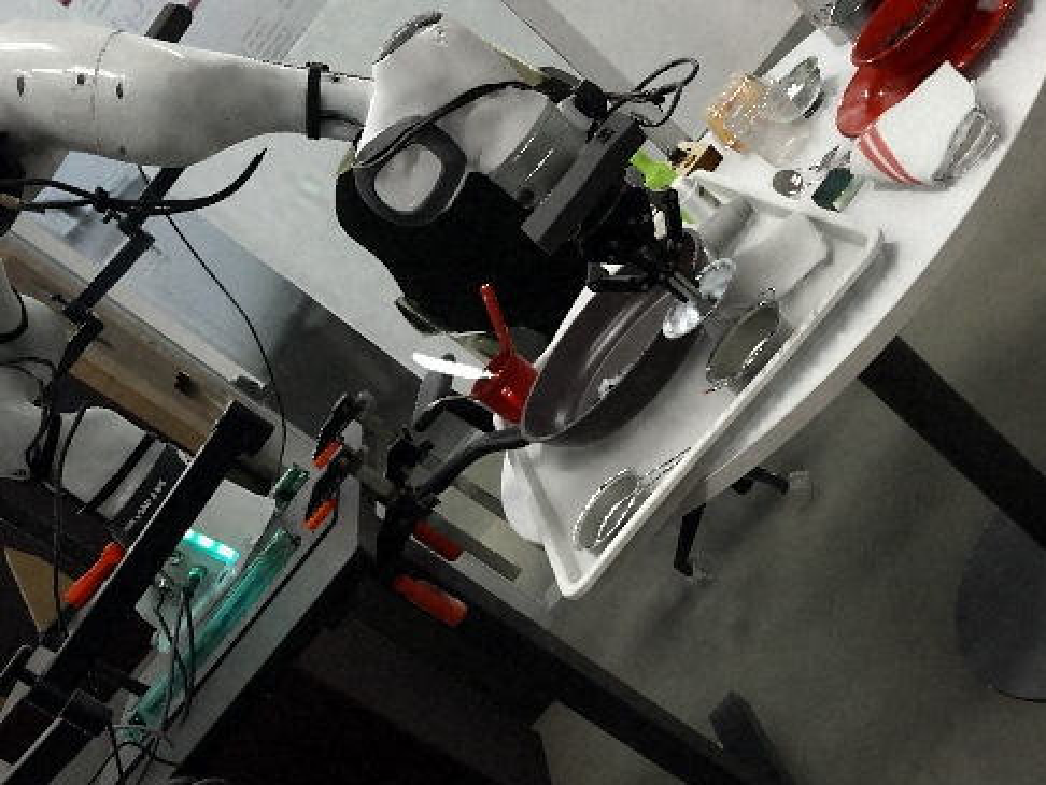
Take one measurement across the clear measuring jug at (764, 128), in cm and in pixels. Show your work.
True size ≈ 7.1 cm
Opposite edges: (748, 145), (792, 102)
Apparent size = √((792 - 748)² + (145 - 102)²) = 62 px
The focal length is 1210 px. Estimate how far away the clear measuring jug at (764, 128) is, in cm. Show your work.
Depth = focal length · true size / apparent size = 1210 · 7.1 / 62 = 138.6 cm
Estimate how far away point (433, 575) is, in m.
1.497
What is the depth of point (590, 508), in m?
1.227
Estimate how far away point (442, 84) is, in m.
1.018
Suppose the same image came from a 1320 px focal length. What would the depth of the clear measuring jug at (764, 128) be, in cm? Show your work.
Depth = focal length · true size / apparent size = 1320 · 7.1 / 62 = 151.2 cm
